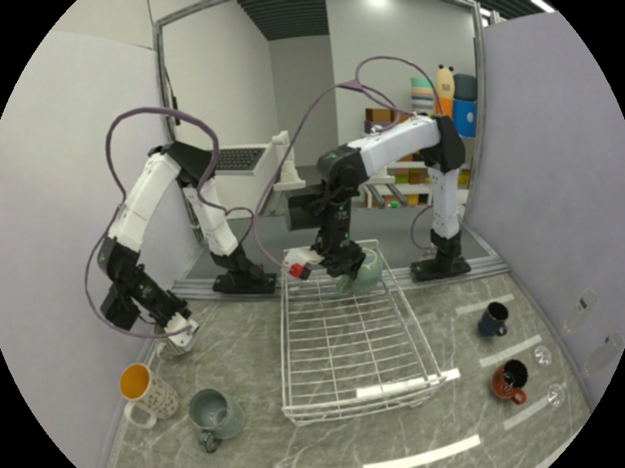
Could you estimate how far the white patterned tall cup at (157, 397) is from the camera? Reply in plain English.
Along the camera's viewing axis, the white patterned tall cup at (157, 397) is 291 millimetres out.

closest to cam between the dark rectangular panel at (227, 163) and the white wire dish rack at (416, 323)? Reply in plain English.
Weighing the dark rectangular panel at (227, 163) against the white wire dish rack at (416, 323) for camera distance, the nearer is the white wire dish rack.

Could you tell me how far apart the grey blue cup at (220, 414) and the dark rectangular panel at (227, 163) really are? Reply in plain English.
The Euclidean distance from the grey blue cup at (220, 414) to the dark rectangular panel at (227, 163) measures 736 millimetres.

